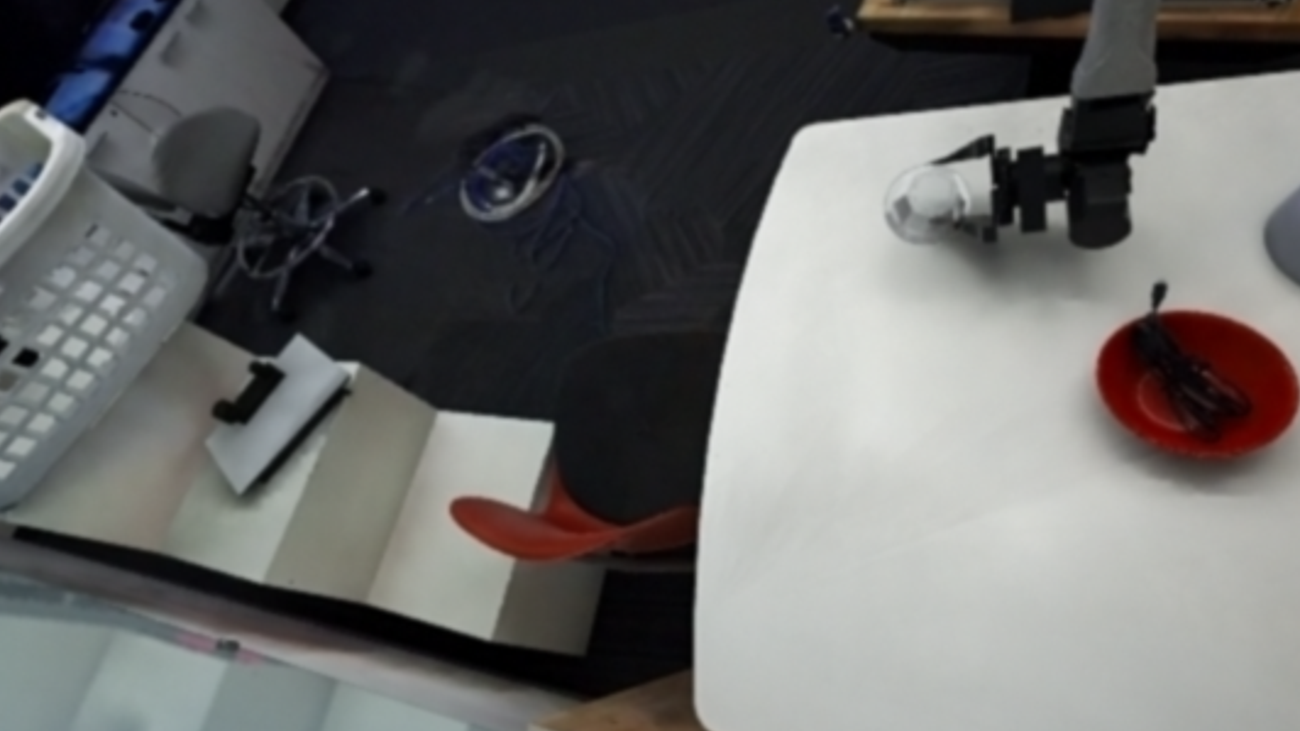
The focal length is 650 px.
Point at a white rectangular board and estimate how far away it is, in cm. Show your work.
Location: (235, 446)
Edges: (222, 471), (329, 357)
Size in pixels = sqrt((329 - 222)**2 + (471 - 357)**2) = 156 px
Actual size ~ 29.6 cm
Depth = focal length * actual size / size in pixels = 650 * 29.6 / 156 = 123.3 cm
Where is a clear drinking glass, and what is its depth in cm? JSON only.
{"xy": [927, 209], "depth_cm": 89.1}
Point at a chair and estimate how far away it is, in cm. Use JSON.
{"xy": [643, 485], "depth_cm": 122.2}
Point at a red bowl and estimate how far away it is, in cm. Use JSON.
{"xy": [1267, 363], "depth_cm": 65.1}
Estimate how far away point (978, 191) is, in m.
0.901
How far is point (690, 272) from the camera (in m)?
1.933
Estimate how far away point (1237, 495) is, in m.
0.643
